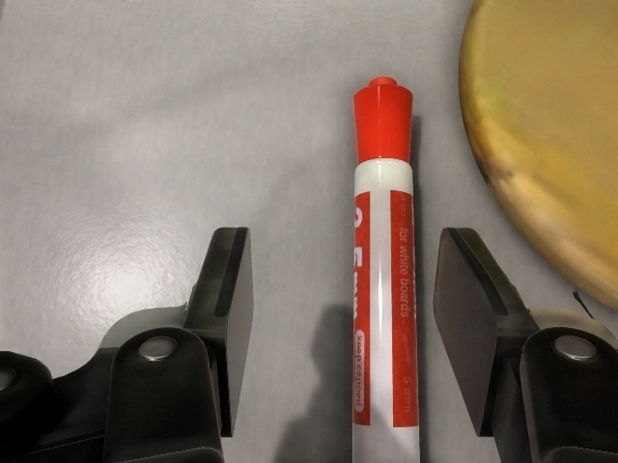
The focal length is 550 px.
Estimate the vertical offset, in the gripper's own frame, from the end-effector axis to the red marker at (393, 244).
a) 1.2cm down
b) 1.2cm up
a
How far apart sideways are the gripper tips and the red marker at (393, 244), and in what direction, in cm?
1.6cm right
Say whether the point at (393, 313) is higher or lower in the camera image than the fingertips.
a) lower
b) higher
a
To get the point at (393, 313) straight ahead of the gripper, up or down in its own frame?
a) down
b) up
a
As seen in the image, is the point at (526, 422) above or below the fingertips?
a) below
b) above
a
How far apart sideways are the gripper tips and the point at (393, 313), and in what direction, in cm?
1.5cm right
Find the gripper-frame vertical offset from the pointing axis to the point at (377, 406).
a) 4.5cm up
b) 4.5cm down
b
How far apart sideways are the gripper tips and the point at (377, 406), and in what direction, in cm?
1.0cm right
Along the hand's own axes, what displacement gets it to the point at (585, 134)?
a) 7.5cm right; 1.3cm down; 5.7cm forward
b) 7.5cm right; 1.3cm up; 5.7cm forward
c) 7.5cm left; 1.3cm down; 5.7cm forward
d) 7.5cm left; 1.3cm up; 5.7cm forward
b
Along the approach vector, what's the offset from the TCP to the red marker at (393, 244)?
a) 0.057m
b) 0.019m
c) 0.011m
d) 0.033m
d
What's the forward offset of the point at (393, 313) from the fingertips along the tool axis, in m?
0.021m
